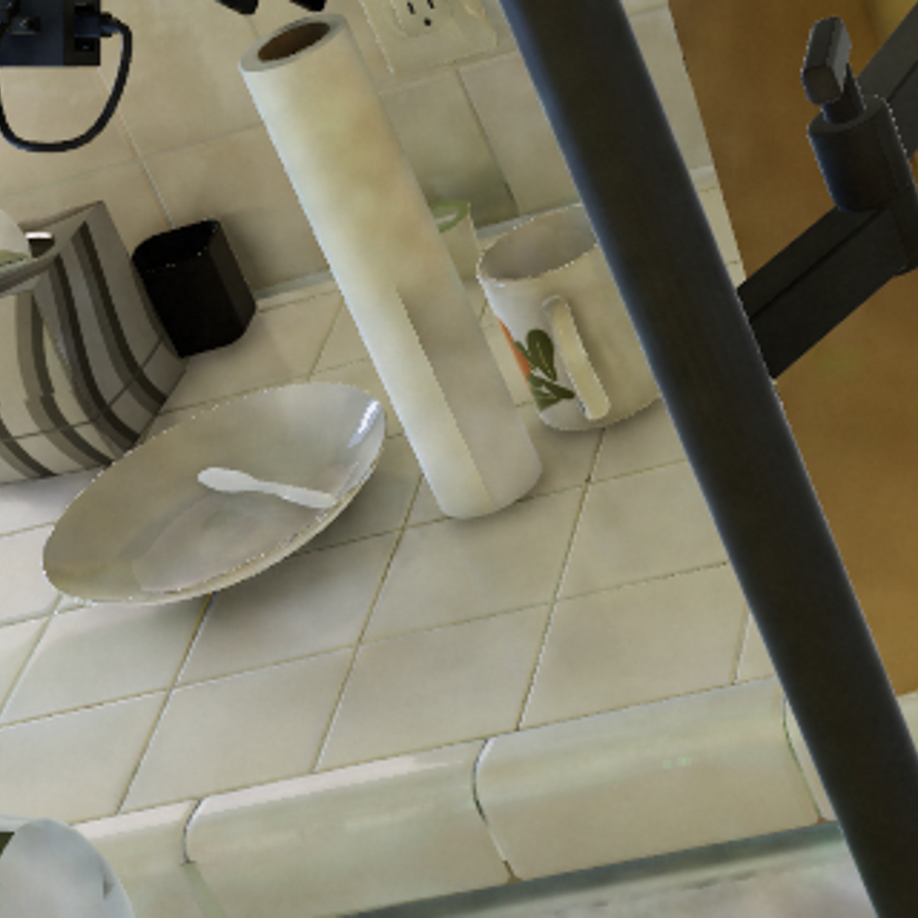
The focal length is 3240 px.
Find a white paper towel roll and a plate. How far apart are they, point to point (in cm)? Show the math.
White paper towel roll: pixel (434, 380), depth ≈ 171.9 cm
Plate: pixel (162, 537), depth ≈ 187.7 cm
Offset in the image plane ≈ 17.9 cm
Depth offset = 187.7 − 171.9 = 15.8 cm
Total distance = √(offset in the image plane² + depth offset²) = √(17.9² + 15.8²) = 23.9 cm
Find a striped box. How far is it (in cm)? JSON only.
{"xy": [41, 400], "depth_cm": 199.2}
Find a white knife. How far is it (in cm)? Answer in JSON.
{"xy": [216, 474], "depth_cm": 190.3}
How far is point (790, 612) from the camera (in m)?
0.936
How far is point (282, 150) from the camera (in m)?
1.673
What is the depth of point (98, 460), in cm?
200.7
